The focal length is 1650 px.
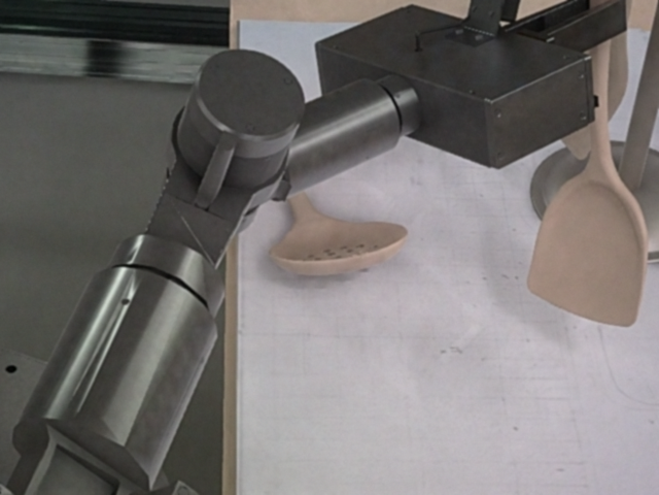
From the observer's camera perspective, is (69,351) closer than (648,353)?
Yes

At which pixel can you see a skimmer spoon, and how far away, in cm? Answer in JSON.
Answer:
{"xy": [313, 241], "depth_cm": 127.8}

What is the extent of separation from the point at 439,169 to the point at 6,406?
0.529 meters

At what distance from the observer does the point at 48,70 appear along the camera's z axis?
7.920ft

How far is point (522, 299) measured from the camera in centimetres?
125.3

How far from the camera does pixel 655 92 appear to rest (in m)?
1.255

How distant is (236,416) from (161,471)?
1.373 ft

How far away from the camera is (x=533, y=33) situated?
1.028 meters

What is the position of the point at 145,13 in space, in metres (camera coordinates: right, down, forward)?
(-0.280, -0.355, 2.503)

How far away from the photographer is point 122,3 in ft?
8.268

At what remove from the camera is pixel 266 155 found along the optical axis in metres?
0.862

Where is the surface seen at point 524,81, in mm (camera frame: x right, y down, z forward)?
(113, -96, 954)

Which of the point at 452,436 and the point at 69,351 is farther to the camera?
the point at 452,436

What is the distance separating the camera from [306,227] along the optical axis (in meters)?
1.281

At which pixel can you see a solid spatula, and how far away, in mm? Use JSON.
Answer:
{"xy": [587, 219], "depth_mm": 1162}

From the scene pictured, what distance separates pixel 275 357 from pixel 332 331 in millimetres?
50

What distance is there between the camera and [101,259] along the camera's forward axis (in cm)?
216.0

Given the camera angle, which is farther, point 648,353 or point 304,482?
point 648,353

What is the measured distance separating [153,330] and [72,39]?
1.716m
